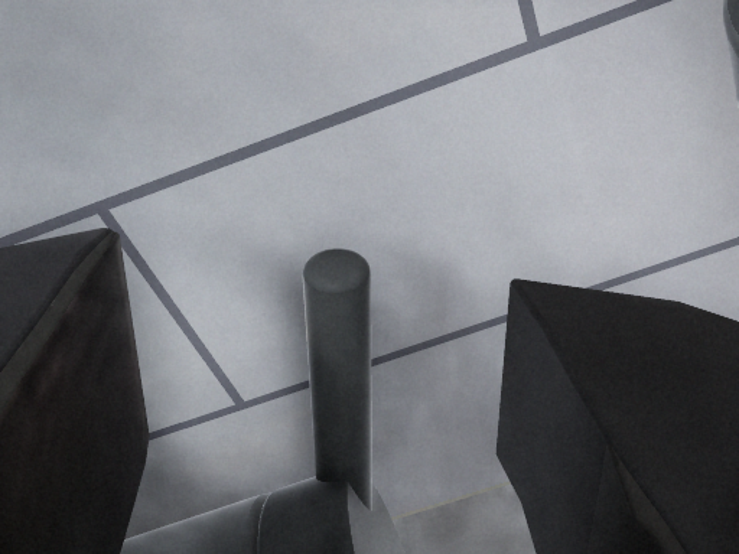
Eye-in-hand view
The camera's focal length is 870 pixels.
The scene depth at the spot at pixel <132, 245> is 9.8 cm.
Seen from the camera, the tap lever at pixel <344, 390> lies at a depth of 9.0 cm.
A straight line from the spot at pixel <300, 88> to the spot at pixel <178, 104> would be 1.2 cm long.
The spot at pixel <300, 88> has a depth from the camera of 8.7 cm.
The distance between the camera and the spot at pixel <178, 104> comes out to 8.7 cm.
Judging by eye, the spot at pixel <309, 292> is 8.4 cm from the camera.
The spot at pixel <462, 270> is at a depth of 10.6 cm.
The segment joining the spot at pixel <132, 245> and the tap lever at pixel <344, 390> has a length of 2.9 cm.
